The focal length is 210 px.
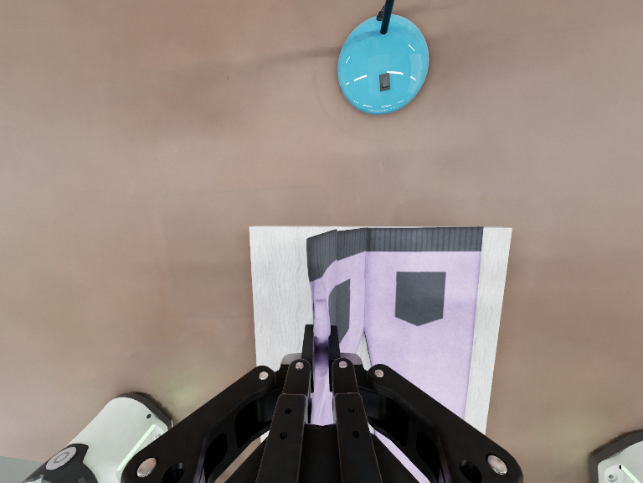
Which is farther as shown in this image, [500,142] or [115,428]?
[115,428]

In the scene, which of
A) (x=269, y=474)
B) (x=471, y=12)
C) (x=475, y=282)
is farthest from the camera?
(x=471, y=12)

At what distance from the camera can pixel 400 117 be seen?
34.7 centimetres

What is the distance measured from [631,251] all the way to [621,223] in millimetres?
52

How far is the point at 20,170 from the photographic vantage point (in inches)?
17.12

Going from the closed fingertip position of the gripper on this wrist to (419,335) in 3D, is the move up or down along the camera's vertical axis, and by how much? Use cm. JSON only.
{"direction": "down", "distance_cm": 6.3}

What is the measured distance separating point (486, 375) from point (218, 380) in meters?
0.509

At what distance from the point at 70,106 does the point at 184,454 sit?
646 mm

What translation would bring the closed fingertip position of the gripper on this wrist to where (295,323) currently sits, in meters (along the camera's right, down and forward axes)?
(-0.041, 0.054, 0.167)

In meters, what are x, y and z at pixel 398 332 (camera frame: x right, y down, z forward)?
(0.114, 0.133, 0.304)

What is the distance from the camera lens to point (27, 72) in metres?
0.402

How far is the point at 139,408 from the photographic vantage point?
458mm

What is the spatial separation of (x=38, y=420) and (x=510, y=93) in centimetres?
126.0

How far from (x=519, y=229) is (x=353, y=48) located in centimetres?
40.1

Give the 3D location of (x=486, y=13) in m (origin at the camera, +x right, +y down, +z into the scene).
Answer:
(0.249, -0.345, 0.314)

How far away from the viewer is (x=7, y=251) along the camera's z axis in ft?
1.537

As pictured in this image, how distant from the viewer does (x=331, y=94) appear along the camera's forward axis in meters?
0.352

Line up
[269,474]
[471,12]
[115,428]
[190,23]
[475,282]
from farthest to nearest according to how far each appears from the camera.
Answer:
1. [115,428]
2. [190,23]
3. [471,12]
4. [475,282]
5. [269,474]

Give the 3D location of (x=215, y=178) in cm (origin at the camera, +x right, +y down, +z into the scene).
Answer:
(-20.1, -12.0, 39.4)

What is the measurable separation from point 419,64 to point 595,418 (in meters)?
0.704

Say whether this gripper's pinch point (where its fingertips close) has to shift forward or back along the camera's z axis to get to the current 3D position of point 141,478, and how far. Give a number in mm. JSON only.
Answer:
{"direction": "back", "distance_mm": 93}

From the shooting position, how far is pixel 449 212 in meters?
0.361

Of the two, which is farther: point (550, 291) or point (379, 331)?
point (550, 291)

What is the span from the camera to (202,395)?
18.57 inches

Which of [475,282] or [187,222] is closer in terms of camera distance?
[475,282]

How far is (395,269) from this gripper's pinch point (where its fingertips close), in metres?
0.173

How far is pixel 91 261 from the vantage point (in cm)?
44.9
